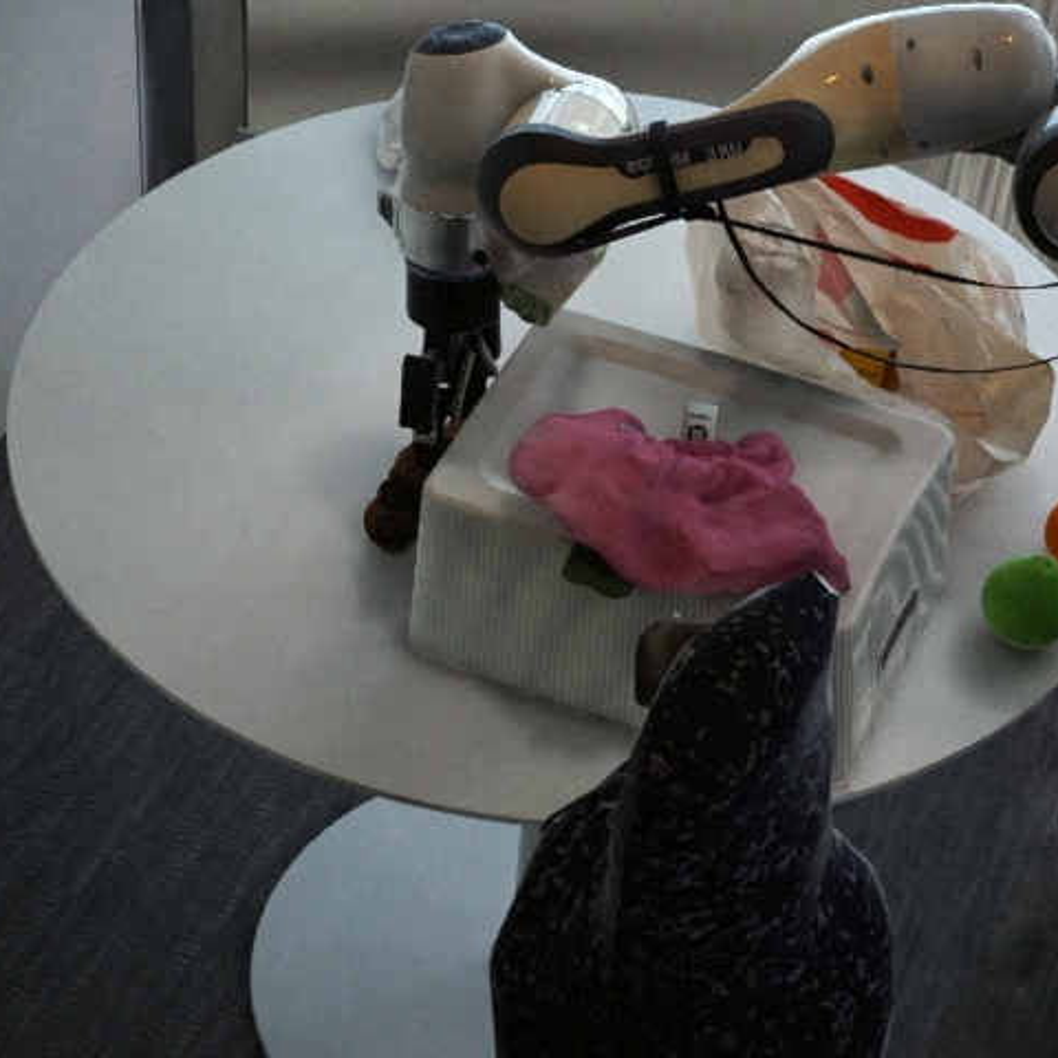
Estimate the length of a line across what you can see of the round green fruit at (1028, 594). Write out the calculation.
True size ≈ 7.5 cm
Opposite edges: (1028, 555), (1028, 647)
Size in the image = 647 - 555 = 92 px
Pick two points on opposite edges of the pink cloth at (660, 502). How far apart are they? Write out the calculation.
True size ≈ 24.0 cm
Opposite edges: (511, 479), (828, 529)
Size in the image = sqrt((828 - 511)^2 + (529 - 479)^2) = 321 px
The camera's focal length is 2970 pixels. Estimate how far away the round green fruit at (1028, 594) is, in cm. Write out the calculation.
Depth = focal length * true size / size in the image = 2970 * 7.5 / 92 = 242.1 cm
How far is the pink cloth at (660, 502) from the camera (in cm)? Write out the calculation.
Depth = focal length * true size / size in the image = 2970 * 24.0 / 321 = 222.1 cm
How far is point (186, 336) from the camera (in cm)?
265.8
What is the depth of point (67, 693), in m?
3.407
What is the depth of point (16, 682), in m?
3.414
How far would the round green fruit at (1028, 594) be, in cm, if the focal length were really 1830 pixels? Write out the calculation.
Depth = focal length * true size / size in the image = 1830 * 7.5 / 92 = 149.2 cm
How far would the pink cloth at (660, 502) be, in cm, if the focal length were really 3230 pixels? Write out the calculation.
Depth = focal length * true size / size in the image = 3230 * 24.0 / 321 = 241.5 cm
